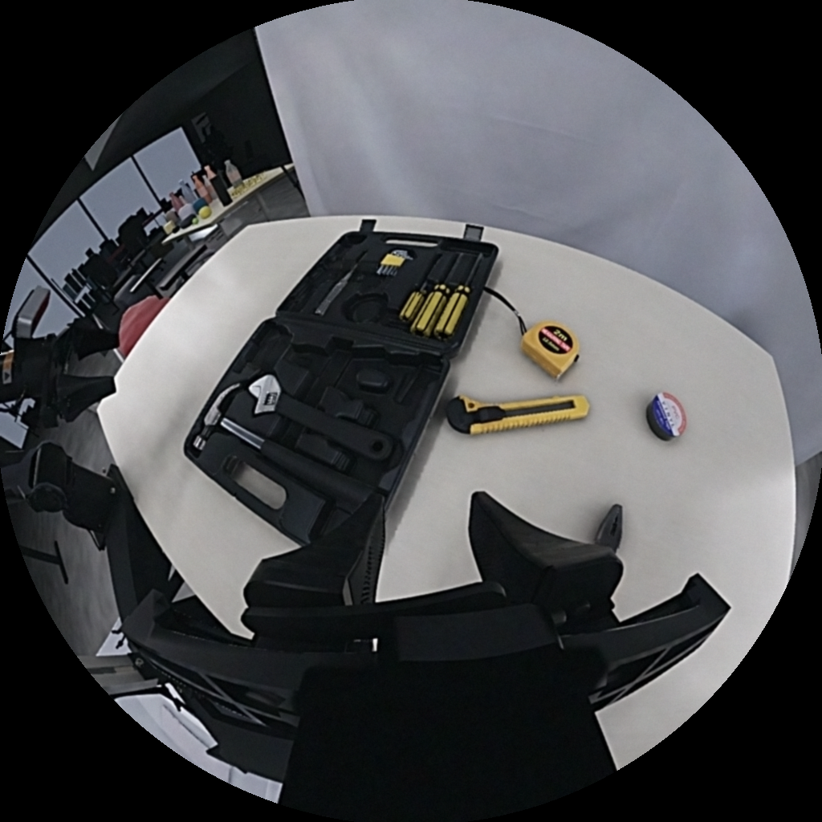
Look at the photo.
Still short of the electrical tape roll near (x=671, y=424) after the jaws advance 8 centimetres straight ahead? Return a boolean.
True
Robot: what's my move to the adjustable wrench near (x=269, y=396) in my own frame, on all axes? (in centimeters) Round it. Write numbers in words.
Sixteen centimetres left / two centimetres up / seventeen centimetres forward.
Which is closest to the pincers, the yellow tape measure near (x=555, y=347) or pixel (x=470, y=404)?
Pixel (x=470, y=404).
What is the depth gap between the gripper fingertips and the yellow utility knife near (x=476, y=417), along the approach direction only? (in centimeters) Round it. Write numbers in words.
Fifteen centimetres.
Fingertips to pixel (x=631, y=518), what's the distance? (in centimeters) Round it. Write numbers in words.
Twenty-two centimetres.
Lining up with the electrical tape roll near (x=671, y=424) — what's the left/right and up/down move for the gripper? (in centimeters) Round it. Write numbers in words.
Twenty-seven centimetres right / one centimetre up.
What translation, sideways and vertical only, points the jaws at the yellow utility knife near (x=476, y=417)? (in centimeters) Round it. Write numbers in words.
Five centimetres right / zero centimetres up.
